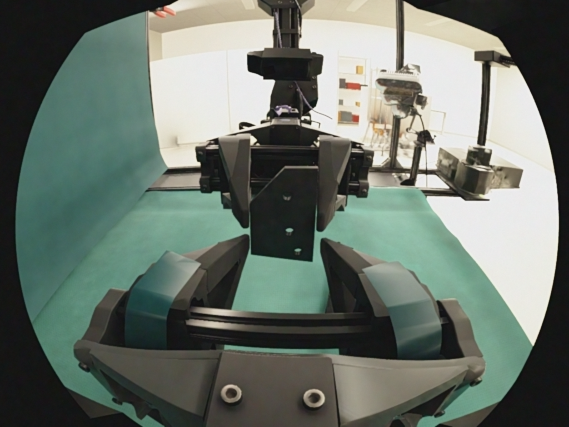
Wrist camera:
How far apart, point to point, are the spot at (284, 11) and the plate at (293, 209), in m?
0.379 m.
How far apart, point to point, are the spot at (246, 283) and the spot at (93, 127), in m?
0.447 m.
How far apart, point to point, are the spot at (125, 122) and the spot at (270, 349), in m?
0.600 m.
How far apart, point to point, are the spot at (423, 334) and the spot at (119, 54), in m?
0.729 m.
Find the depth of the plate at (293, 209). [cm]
14.3 cm.
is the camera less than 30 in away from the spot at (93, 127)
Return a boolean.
True
